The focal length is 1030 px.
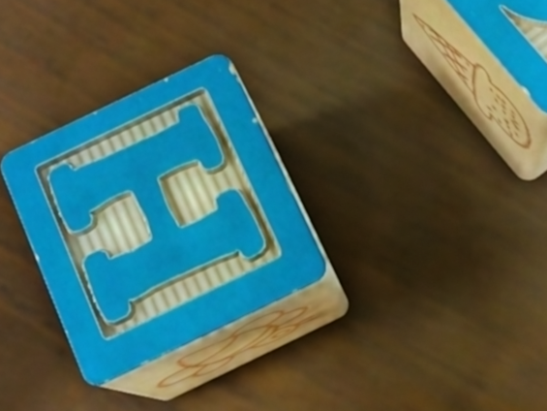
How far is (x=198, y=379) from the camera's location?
13.7 centimetres

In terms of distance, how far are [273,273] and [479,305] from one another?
0.126 ft

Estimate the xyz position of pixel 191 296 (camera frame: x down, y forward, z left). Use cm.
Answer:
(1.0, 11.5, 0.9)

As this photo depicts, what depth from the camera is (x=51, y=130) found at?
0.154 m

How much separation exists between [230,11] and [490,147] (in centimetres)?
4.4

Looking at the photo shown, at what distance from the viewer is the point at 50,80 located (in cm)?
15.6

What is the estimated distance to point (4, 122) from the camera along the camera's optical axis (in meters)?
0.156

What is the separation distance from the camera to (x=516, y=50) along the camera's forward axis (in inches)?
4.54

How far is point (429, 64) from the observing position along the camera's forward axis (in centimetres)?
14.4

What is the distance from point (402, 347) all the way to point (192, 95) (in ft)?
0.151

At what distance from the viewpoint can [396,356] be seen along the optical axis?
0.139 metres

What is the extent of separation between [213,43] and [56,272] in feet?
0.167

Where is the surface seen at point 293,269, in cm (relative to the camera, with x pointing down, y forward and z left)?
(0.7, 11.3, -0.2)

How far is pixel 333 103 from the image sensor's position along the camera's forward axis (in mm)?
149

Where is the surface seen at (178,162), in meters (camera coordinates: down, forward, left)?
(-0.005, 0.118, 0.011)

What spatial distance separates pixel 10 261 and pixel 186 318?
1.84 inches

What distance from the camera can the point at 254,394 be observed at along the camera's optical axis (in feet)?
0.461

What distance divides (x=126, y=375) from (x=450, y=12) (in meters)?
0.056
